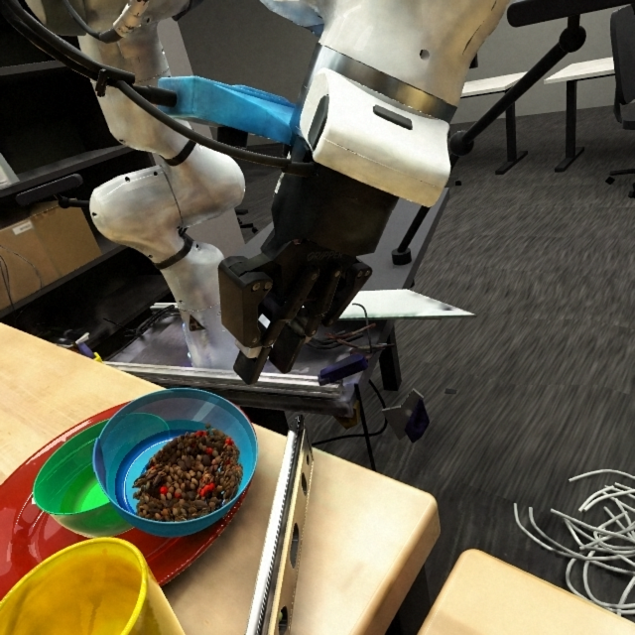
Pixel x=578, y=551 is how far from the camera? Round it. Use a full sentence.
The depth at pixel x=578, y=551 is 128 cm.
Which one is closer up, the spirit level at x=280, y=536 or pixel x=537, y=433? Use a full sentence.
The nearer to the camera, of the spirit level at x=280, y=536 and pixel x=537, y=433, is the spirit level at x=280, y=536.
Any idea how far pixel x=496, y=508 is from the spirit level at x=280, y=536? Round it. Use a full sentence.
Taking depth into account, pixel x=496, y=508 and the spirit level at x=280, y=536 are 131 cm apart.
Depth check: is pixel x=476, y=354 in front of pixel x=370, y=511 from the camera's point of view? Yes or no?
no
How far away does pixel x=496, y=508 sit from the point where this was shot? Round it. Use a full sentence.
From the look of it, pixel x=496, y=508 is 144 cm from the camera.
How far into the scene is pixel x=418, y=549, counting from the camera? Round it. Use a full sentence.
The depth of pixel x=418, y=549 is 36 cm.
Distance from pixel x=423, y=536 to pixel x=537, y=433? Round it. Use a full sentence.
The distance separating pixel x=537, y=433 and pixel x=423, y=536 is roughly 147 cm.
